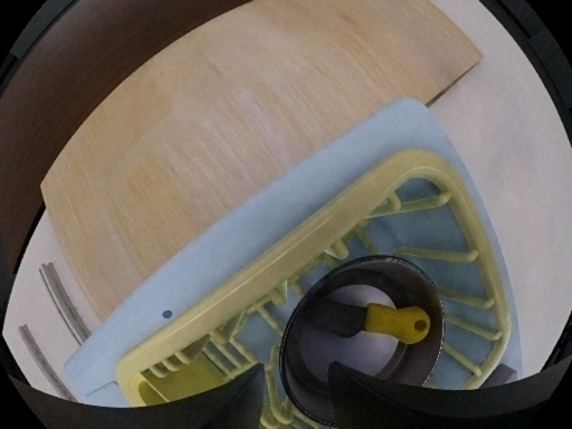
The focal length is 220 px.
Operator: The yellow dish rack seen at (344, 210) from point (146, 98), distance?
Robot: ~20.9 cm
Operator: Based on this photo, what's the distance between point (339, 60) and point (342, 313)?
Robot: ~20.8 cm
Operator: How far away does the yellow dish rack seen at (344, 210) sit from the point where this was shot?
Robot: ~6.6 cm
